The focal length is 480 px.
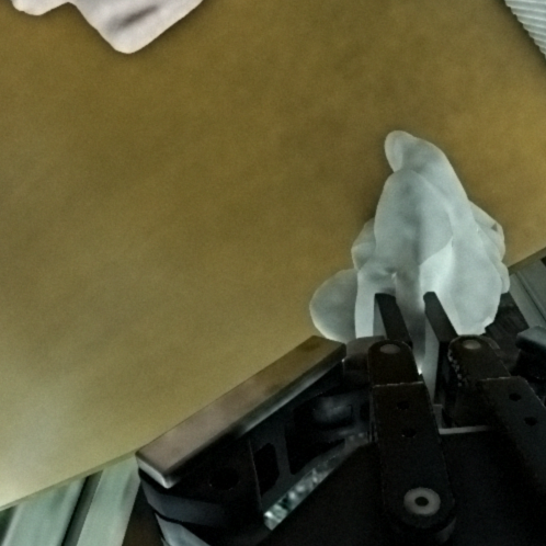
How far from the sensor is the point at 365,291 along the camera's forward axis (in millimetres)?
168

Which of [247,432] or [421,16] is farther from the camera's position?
[421,16]

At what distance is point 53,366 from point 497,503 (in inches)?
16.88

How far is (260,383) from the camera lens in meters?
0.10

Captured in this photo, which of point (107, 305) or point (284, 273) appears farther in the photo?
point (107, 305)

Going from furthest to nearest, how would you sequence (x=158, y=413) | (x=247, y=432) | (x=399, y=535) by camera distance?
(x=158, y=413) > (x=247, y=432) > (x=399, y=535)

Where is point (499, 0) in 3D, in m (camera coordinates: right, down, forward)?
(0.131, -0.168, 0.236)

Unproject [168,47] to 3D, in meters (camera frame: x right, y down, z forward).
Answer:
(-0.068, -0.139, 0.273)

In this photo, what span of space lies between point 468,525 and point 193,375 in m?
0.35

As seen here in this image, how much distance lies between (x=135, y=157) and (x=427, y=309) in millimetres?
236

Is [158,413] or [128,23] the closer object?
[128,23]

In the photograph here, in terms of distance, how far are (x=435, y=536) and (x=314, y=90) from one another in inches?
10.46

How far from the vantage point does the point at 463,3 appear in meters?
0.24

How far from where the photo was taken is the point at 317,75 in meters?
0.28

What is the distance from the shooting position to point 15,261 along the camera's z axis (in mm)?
363

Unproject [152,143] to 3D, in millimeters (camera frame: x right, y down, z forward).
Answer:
(-81, -86, 306)

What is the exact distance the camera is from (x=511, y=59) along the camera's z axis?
0.25m

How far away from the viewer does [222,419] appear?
92mm

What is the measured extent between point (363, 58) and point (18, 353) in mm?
390

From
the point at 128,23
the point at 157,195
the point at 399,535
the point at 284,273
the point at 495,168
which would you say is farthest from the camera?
the point at 284,273

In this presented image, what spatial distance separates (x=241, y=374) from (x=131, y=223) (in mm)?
155

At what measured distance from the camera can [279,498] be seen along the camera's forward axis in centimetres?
10.7

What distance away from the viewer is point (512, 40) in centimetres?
24.7
